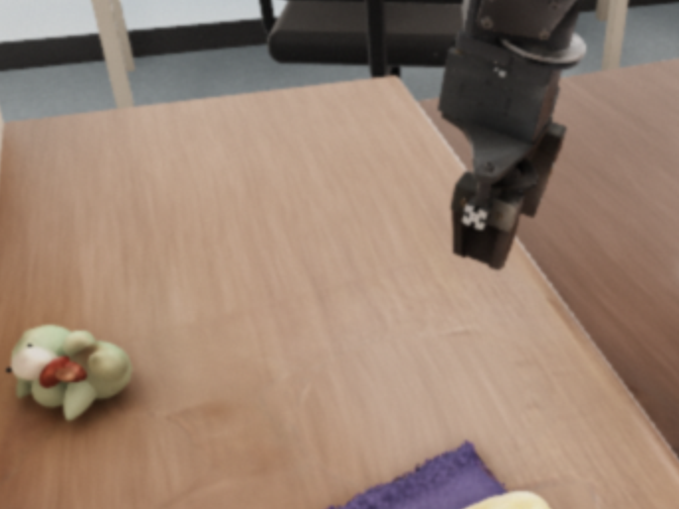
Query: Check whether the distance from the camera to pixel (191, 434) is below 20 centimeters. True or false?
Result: false
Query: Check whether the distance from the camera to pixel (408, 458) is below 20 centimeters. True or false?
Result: false
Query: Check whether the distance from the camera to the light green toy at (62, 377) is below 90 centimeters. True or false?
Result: true
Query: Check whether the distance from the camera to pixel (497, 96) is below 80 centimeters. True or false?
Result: true
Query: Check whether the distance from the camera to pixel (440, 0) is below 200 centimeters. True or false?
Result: true
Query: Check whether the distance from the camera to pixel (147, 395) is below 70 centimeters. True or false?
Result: true
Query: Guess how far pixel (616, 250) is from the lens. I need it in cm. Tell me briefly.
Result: 61.7 centimeters, roughly.
